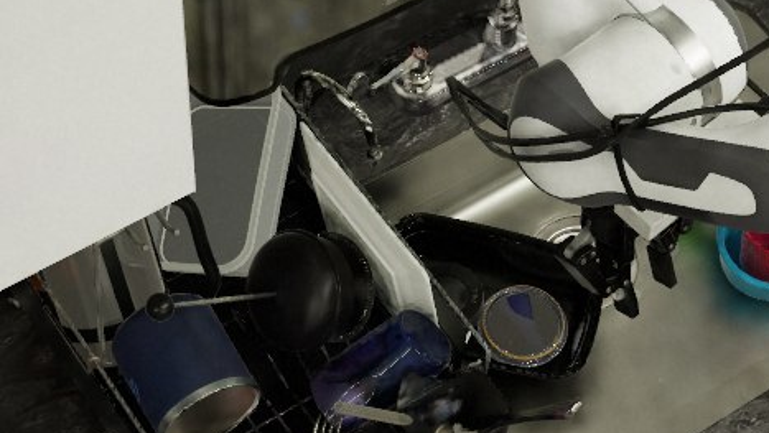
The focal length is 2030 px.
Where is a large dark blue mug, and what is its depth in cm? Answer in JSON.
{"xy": [178, 386], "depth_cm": 160.4}
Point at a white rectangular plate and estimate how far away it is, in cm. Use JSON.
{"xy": [392, 272], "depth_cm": 166.9}
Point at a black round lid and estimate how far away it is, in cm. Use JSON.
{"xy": [305, 311], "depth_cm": 166.9}
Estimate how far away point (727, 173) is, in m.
1.253
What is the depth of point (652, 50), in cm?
136.2
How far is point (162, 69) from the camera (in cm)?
126.2
